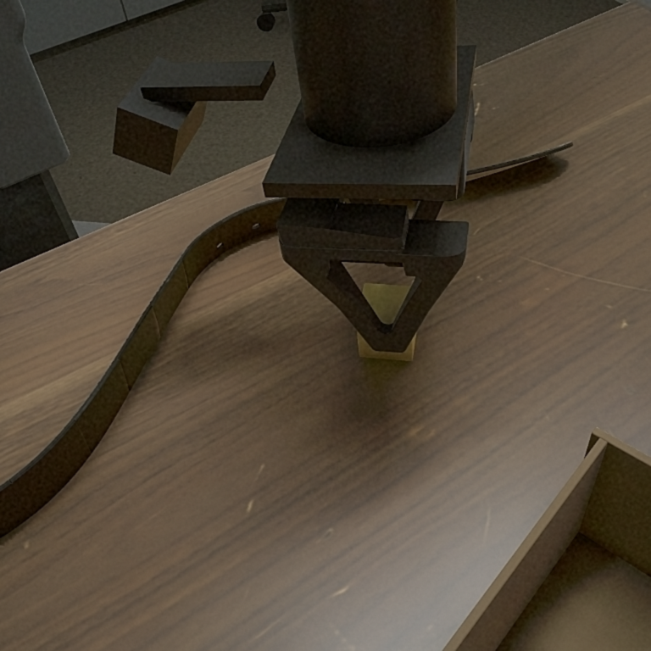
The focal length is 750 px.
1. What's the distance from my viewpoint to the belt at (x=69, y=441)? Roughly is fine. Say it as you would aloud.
Thirty-two centimetres.
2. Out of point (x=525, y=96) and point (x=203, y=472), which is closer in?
Point (x=203, y=472).
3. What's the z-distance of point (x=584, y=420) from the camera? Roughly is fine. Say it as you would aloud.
Thirty-three centimetres.
